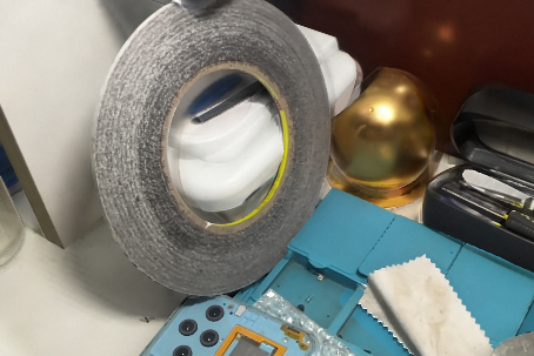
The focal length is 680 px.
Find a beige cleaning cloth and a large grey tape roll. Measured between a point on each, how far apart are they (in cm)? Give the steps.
Beige cleaning cloth: pixel (419, 303), depth ~ 33.6 cm
Large grey tape roll: pixel (131, 140), depth ~ 29.5 cm
Difference in the image plane ~ 15.4 cm
Depth difference = 33.6 - 29.5 = 4.1 cm
Distance = sqrt(difference in the image plane**2 + depth difference**2) = sqrt(15.4**2 + 4.1**2) = 15.9 cm
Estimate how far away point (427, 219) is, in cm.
37.9
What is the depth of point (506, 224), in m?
0.363
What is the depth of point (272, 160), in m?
0.360
